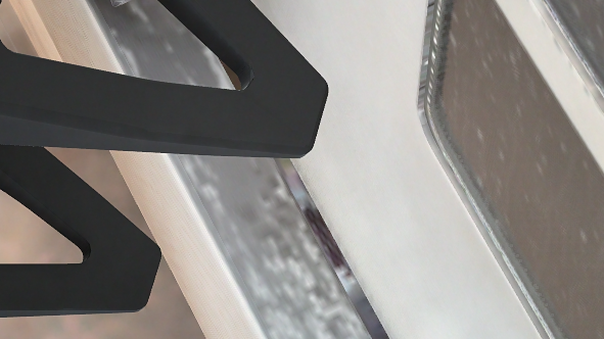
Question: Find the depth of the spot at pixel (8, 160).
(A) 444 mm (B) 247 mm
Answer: A

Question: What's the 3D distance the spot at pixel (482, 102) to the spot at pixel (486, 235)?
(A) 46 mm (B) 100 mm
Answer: A

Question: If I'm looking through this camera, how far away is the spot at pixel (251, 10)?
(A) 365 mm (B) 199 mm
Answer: A

